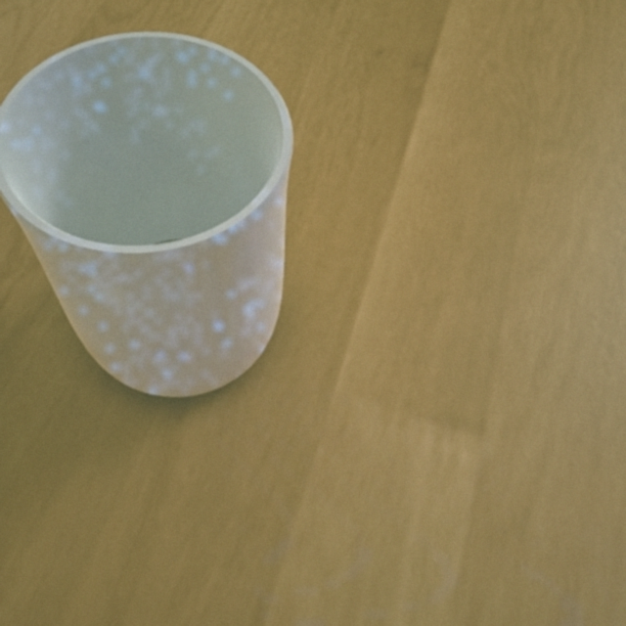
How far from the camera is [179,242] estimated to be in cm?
14.1

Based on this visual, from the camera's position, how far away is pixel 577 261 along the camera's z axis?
25.6 centimetres

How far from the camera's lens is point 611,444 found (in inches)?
8.69

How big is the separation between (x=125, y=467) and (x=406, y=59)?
0.214 metres

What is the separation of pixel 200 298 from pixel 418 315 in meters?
0.102

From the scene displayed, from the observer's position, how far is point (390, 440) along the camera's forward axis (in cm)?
21.6

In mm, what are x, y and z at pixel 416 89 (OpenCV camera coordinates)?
(45, -98, 295)

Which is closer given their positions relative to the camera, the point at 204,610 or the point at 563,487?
the point at 204,610

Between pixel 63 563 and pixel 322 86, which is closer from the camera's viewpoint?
pixel 63 563

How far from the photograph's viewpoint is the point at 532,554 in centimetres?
20.2

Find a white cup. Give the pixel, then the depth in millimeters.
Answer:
[187,275], 150 millimeters

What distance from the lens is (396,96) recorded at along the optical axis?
29.2 cm

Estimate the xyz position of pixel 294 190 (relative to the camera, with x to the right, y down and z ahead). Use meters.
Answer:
(-0.007, -0.048, 0.263)

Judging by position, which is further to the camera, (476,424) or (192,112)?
(476,424)

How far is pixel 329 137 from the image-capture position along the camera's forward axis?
0.912ft

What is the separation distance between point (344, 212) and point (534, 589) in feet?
0.476

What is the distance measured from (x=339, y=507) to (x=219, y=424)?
46mm

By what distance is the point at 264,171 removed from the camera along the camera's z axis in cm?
18.7
